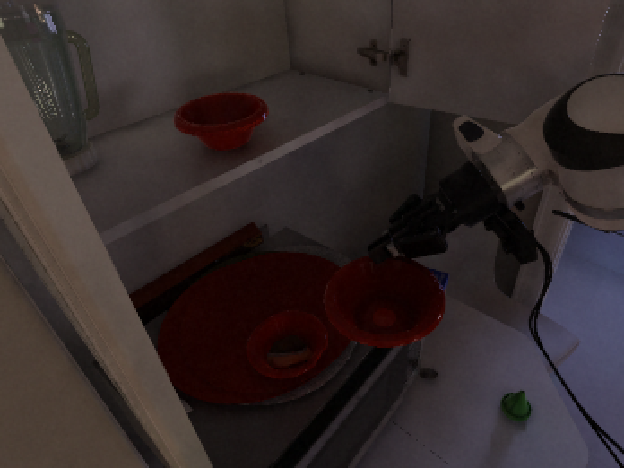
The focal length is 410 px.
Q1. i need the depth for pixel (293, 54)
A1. Around 977 mm.

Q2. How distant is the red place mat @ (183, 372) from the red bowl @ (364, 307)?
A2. Roughly 430 mm in a straight line.

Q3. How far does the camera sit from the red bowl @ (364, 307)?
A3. Roughly 563 mm from the viewpoint.

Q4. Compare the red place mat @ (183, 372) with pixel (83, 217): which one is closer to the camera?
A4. I'd say pixel (83, 217).

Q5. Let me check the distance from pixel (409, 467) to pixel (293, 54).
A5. Estimated: 986 mm.

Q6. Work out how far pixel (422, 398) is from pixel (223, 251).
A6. Straight line: 627 mm.

